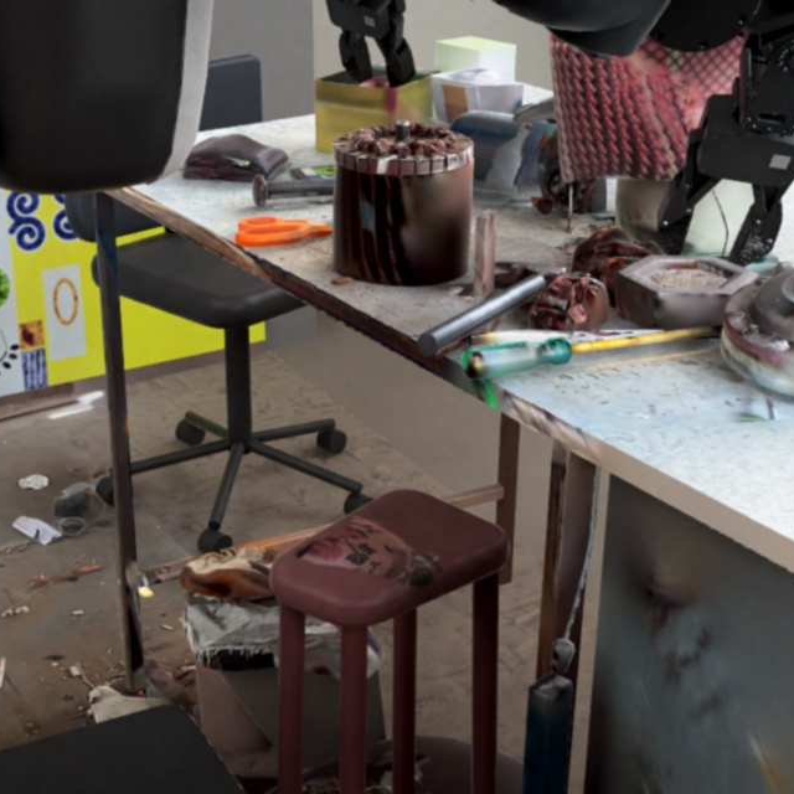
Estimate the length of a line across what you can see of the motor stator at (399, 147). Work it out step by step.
Real size ≈ 13.2 cm
Edges: (332, 147), (472, 147)
Apparent size = 472 - 332 = 140 px
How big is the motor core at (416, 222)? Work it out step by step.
Real size ≈ 13.3 cm
Edges: (332, 222), (471, 222)
Apparent size = 471 - 332 = 139 px
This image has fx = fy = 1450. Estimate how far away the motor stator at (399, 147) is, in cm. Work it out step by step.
Distance = focal length * real size / apparent size = 1450 * 13.2 / 140 = 136.7 cm
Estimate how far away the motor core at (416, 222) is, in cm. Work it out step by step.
Distance = focal length * real size / apparent size = 1450 * 13.3 / 139 = 138.7 cm
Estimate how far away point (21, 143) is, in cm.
98.6
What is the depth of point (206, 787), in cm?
155.1
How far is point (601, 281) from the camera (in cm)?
127.2
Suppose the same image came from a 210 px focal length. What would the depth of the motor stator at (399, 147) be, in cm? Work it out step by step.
Distance = focal length * real size / apparent size = 210 * 13.2 / 140 = 19.8 cm
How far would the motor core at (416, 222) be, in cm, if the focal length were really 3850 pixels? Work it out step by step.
Distance = focal length * real size / apparent size = 3850 * 13.3 / 139 = 368.4 cm
